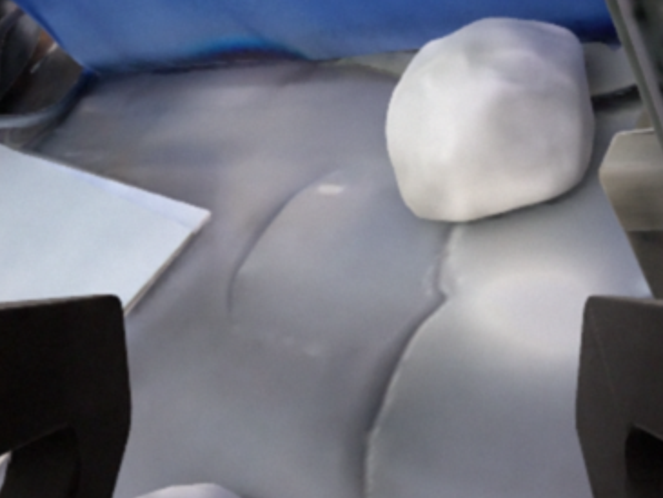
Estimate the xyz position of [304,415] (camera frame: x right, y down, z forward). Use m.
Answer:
(-0.010, 0.059, 0.298)

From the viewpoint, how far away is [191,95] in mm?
508

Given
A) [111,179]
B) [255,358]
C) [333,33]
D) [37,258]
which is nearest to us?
[255,358]

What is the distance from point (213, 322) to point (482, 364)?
5.17 inches

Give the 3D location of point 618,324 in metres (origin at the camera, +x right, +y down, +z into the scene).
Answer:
(0.024, 0.006, 0.068)

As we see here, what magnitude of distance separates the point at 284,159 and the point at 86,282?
0.383 feet

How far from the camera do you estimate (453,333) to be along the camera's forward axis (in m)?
0.287

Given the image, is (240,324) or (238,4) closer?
(240,324)

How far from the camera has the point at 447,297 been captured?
29.8cm

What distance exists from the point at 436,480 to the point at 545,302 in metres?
0.069

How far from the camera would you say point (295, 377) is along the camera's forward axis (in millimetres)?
312

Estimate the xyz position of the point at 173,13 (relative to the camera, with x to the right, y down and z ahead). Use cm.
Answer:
(-9.2, -13.7, 46.7)

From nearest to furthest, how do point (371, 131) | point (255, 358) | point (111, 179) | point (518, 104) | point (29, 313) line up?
point (29, 313) → point (518, 104) → point (255, 358) → point (371, 131) → point (111, 179)

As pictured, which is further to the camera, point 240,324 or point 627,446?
point 240,324

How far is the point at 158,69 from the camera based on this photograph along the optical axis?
1.832ft

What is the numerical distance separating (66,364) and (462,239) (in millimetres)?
258

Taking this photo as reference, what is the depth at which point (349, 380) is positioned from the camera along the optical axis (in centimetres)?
29.7

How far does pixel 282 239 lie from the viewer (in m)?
0.369

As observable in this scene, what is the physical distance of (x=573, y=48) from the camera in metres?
0.311

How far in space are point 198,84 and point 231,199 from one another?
0.134 meters

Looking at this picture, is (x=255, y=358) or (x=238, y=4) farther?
(x=238, y=4)

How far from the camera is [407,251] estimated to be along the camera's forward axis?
1.062 feet

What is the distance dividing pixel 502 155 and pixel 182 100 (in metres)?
0.274
